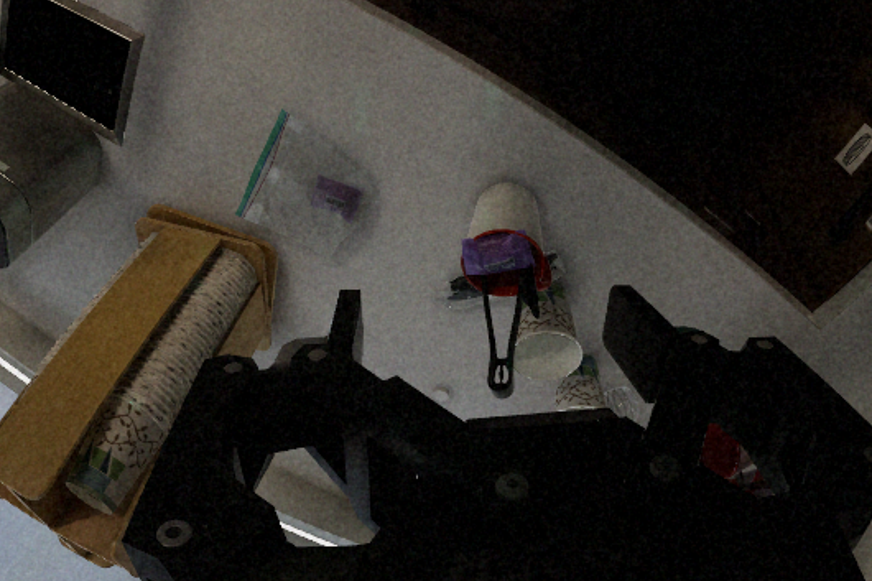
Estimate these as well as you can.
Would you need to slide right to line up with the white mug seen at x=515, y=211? Yes.
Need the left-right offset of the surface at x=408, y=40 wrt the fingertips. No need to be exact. 1 centimetre to the left.
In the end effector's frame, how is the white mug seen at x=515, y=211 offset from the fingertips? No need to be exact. It's 10 centimetres right, 7 centimetres down and 36 centimetres forward.
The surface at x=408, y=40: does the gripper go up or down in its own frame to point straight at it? In the gripper frame, pointing straight at the surface at x=408, y=40 requires the gripper to move up.
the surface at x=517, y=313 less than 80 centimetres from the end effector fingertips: Yes.
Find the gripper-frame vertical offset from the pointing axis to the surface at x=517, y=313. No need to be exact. The up/down offset of the surface at x=517, y=313 from the tool axis, in the gripper's frame, is 16 centimetres down.
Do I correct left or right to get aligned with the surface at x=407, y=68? Left.
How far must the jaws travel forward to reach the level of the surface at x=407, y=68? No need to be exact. 42 centimetres.
